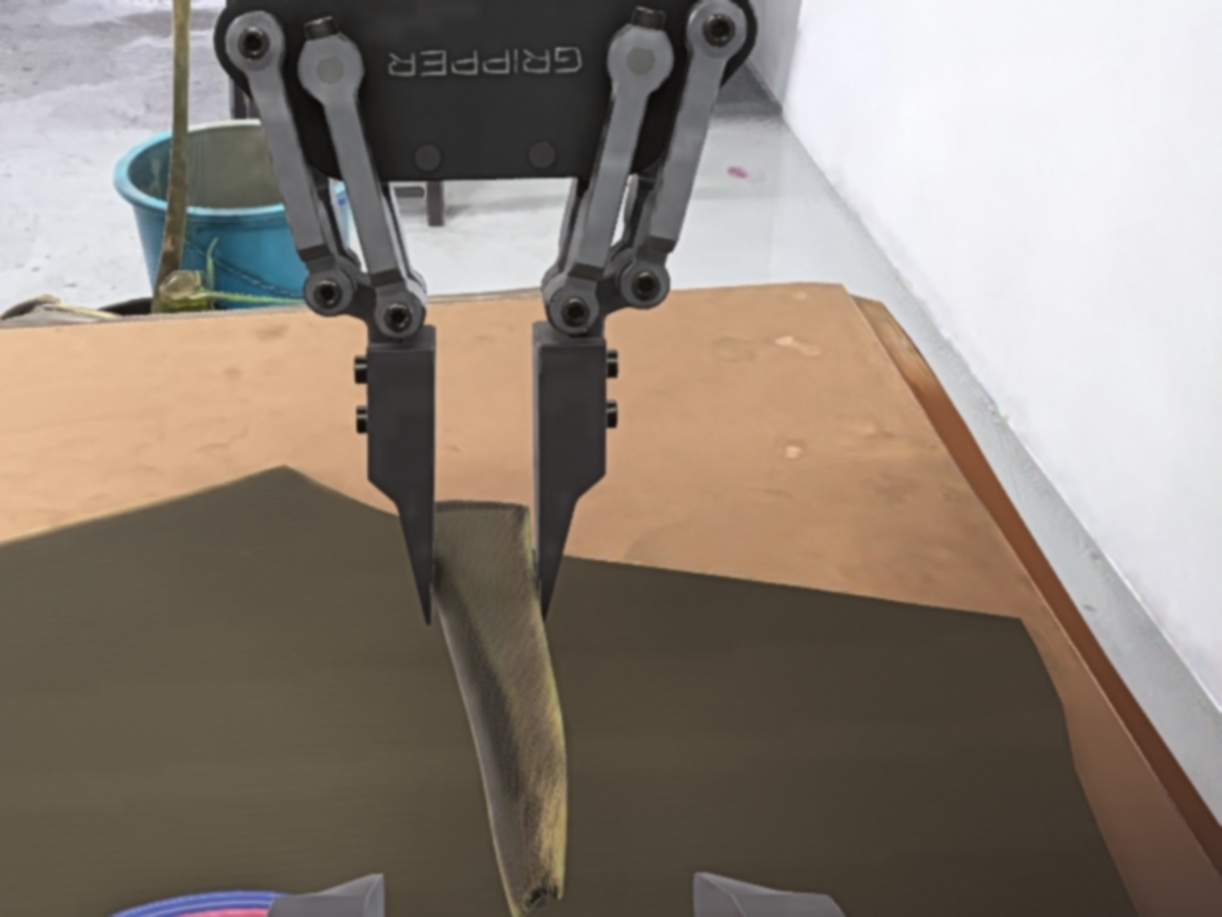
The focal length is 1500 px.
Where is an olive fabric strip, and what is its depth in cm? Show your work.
Location: (468, 581)
Endpoints: (466, 710), (558, 696)
Size in the image = sqrt((558 - 466)^2 + (710 - 696)^2) = 93 px
True size: about 1.7 cm
Depth = focal length * true size / size in the image = 1500 * 1.7 / 93 = 27.4 cm
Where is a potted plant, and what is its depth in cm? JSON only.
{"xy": [190, 295], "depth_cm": 181.7}
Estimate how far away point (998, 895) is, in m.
0.345
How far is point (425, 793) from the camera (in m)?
0.377
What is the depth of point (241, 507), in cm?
48.3
